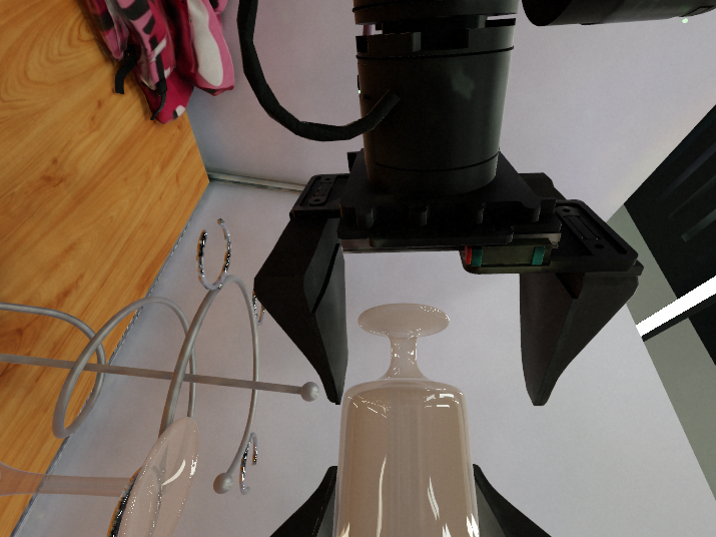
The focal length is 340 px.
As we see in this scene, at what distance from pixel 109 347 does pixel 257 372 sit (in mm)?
311

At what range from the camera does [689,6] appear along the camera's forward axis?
102 mm

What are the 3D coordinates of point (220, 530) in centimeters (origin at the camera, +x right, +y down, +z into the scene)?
(-16.4, 32.0, 44.3)

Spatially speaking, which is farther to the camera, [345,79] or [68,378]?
[345,79]

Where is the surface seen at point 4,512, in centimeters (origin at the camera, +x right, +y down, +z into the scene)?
(-36.3, 25.2, 39.4)

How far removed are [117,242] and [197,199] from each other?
0.234 metres

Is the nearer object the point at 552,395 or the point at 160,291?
the point at 552,395

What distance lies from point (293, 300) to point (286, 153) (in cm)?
65.3

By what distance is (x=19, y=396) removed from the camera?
0.389 m

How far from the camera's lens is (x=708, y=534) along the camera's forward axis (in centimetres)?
46.1

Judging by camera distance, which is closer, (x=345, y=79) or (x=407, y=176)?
(x=407, y=176)

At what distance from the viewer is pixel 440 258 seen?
2.347ft

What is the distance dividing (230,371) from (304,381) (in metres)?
0.116

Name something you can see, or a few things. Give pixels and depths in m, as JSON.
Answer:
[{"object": "clear wine glass", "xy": [385, 482], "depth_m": 0.145}]

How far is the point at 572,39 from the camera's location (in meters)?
0.487

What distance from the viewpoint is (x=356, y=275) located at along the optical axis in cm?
67.5

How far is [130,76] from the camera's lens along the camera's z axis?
47.3cm

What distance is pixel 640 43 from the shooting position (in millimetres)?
478
